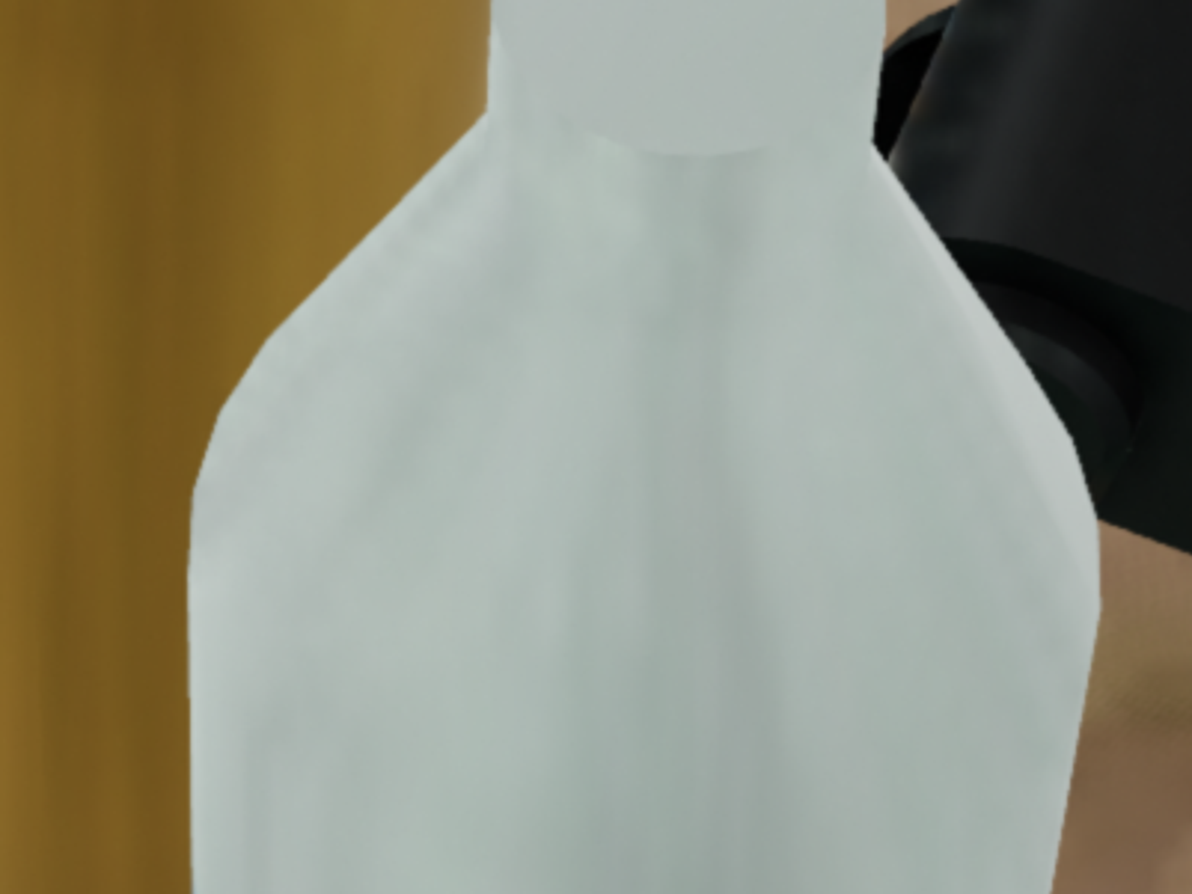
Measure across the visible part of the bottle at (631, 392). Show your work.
Actual size ≈ 6.3 cm
Edge pixels: (232, 392), (1042, 392)
Size in the image = 1042 - 232 = 810 px
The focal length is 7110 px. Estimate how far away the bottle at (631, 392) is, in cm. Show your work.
Depth = focal length × actual size / size in the image = 7110 × 6.3 / 810 = 55.3 cm
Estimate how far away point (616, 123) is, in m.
0.496
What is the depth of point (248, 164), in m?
0.594
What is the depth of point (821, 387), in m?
0.518
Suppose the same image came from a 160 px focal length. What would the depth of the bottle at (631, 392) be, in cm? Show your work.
Depth = focal length × actual size / size in the image = 160 × 6.3 / 810 = 1.2 cm
